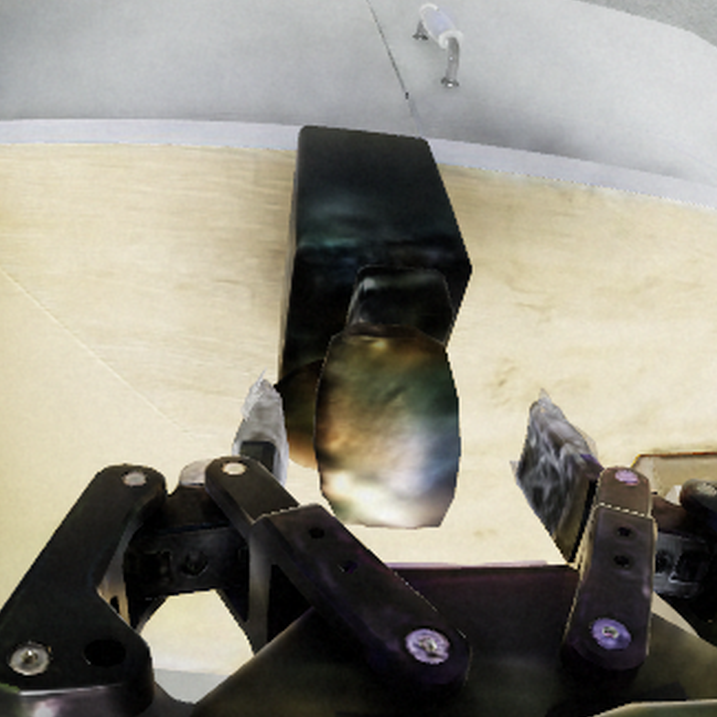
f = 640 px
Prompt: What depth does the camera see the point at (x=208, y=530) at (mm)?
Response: 109 mm

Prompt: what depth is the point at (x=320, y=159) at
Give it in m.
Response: 0.226 m

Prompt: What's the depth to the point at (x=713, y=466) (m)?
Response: 0.417 m

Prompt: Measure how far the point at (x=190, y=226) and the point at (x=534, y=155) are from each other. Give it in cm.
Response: 16.6 cm

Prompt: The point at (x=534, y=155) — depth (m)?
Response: 0.292 m

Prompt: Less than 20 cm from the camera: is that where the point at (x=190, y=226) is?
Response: no

